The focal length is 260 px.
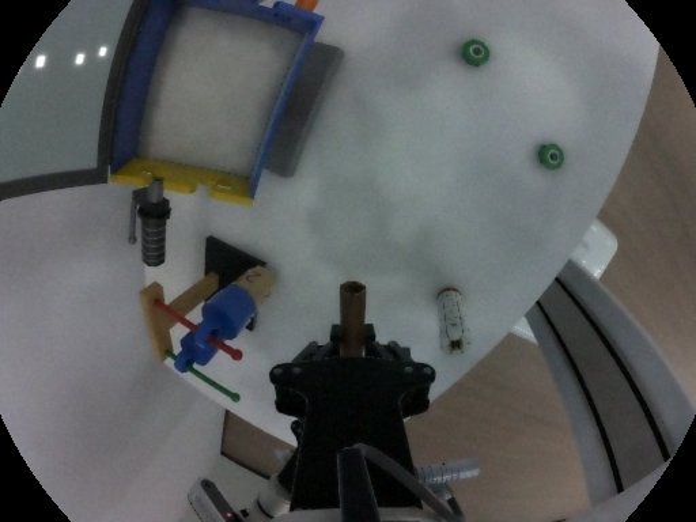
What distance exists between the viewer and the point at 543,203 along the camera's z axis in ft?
0.728

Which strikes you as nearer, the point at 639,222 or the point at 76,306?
the point at 76,306

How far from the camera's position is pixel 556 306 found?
0.442 meters

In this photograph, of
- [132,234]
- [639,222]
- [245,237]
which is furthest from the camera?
[639,222]

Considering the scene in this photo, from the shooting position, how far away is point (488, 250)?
0.260 metres

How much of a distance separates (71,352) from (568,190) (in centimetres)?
83.0

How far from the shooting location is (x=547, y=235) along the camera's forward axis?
0.767 ft

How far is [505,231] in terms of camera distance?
0.810ft

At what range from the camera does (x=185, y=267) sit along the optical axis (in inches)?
15.32

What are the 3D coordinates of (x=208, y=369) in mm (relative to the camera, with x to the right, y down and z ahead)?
(-322, 250, 512)

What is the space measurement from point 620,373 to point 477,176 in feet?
1.249

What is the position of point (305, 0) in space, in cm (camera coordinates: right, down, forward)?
(-2.9, -17.8, 11.4)

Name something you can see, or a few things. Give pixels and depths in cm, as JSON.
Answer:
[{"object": "cap", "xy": [220, 316], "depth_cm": 24.1}, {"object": "collar", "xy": [547, 161], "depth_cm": 19.4}, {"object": "rack", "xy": [222, 263], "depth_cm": 34.4}, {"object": "octagonal cylinder", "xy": [451, 328], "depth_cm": 22.3}]

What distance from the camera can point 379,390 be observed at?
0.375 ft

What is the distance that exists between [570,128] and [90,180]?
15.95 inches

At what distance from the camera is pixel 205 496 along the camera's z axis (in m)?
0.168

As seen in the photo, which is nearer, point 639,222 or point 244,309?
point 244,309

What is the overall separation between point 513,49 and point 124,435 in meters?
1.283
